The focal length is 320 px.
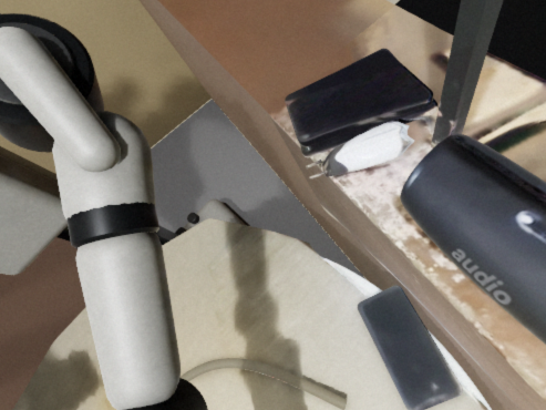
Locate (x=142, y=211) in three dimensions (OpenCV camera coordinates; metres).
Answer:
(-0.099, 0.005, 0.247)

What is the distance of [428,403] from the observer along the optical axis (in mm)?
395

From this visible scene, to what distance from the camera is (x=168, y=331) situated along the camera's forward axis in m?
0.245

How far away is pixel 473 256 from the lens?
0.259m

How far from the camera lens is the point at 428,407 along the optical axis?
1.292ft

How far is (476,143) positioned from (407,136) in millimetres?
103

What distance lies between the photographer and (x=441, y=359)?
0.407 metres

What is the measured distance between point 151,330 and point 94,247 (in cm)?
7.1

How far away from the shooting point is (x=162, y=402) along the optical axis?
233 millimetres

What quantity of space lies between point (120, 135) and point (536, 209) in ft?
1.025

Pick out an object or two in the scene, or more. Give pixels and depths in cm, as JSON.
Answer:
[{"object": "black smartphone", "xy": [390, 335], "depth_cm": 43.5}, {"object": "black cylindrical speaker", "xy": [493, 242], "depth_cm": 24.5}, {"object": "black rectangular box", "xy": [326, 115], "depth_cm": 41.5}, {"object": "long grey tube", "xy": [294, 379], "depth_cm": 45.0}]

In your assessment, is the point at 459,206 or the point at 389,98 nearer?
the point at 459,206

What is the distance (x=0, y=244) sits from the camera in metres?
0.523

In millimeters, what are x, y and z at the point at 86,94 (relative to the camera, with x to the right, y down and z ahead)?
(-140, -83, 245)

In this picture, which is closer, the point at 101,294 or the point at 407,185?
the point at 101,294

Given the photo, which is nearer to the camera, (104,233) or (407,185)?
(104,233)

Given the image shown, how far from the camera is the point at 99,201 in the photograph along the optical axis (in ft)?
0.756

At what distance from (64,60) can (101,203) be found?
110 millimetres
